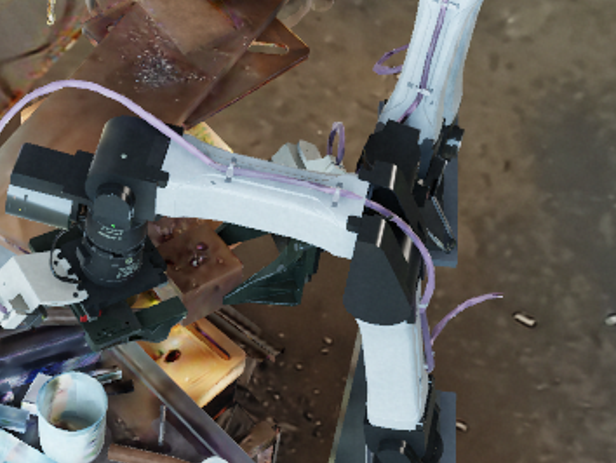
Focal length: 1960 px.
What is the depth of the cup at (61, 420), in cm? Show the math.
Actual span ≈ 6.7 cm
Edge pixels: (38, 420), (105, 420)
Apparent span = 105 - 38 = 67 px
Distance = focal length * actual span / apparent span = 1960 * 6.7 / 67 = 196.0 cm
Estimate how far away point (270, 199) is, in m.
1.71
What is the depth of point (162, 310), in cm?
187.1
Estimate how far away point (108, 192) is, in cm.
169.8
